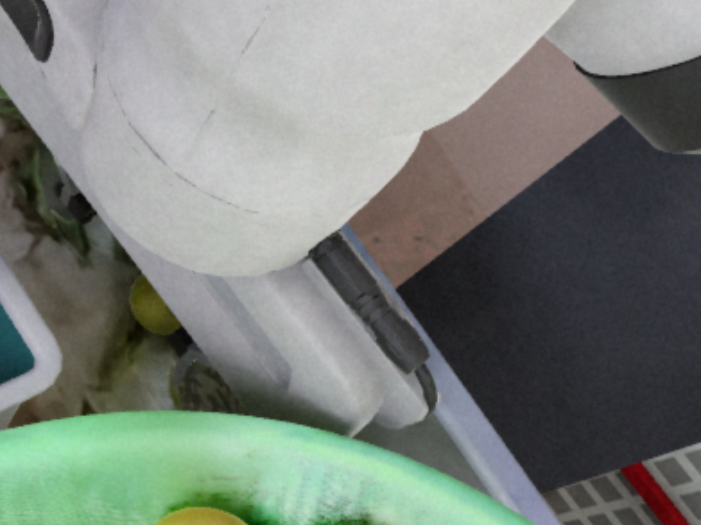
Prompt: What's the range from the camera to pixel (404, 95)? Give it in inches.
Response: 6.6 inches.

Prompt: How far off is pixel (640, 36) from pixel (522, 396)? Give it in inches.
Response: 11.9 inches.

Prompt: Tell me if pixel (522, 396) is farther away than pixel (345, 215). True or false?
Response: True.

